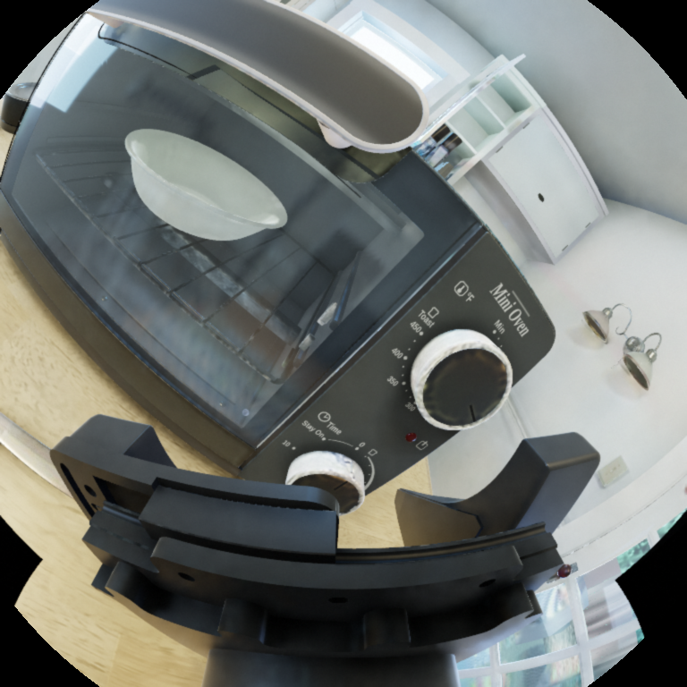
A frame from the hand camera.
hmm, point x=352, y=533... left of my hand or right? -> right
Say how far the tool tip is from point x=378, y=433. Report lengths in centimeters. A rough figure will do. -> 5 cm
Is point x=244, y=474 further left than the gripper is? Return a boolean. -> true
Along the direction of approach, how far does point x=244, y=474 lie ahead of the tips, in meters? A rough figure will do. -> 0.01 m
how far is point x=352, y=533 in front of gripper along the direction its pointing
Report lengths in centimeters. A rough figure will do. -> 3 cm
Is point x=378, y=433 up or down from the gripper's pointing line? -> up
